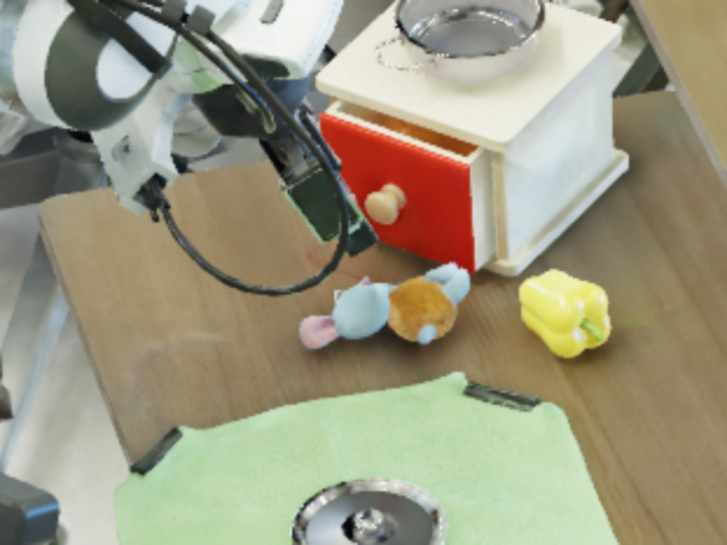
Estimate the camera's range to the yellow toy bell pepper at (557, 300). The depth is 4.5 metres.
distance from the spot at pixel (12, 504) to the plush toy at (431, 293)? 0.8 metres or so.
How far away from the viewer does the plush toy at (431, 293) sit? Maybe 4.5 metres.
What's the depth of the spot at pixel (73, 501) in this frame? Its depth is about 5.5 metres.
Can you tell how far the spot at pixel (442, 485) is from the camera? Approximately 4.4 metres.
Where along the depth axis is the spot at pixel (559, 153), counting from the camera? Its depth is about 4.6 metres.
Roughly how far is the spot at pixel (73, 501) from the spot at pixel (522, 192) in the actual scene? I'd say 1.0 metres.
